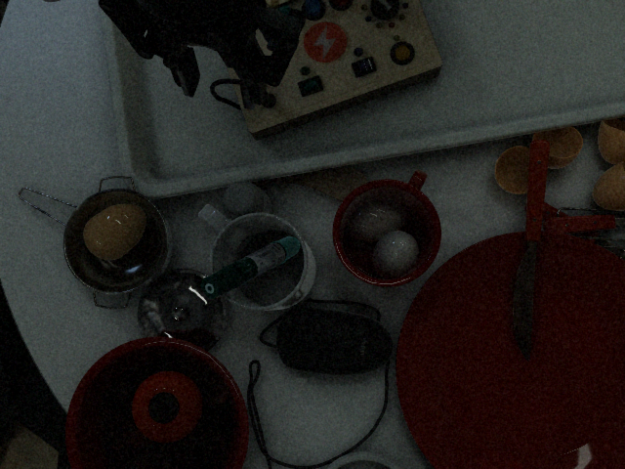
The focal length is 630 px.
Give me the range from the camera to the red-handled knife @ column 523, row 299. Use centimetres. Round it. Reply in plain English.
58 centimetres from the camera.
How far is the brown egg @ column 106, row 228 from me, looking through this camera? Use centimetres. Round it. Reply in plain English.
Looks like 57 centimetres.
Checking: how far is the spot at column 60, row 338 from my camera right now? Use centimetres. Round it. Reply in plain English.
62 centimetres, roughly.
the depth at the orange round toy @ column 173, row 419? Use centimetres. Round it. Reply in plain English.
55 centimetres, roughly.
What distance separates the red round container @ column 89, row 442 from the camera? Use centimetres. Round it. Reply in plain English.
Around 57 centimetres.
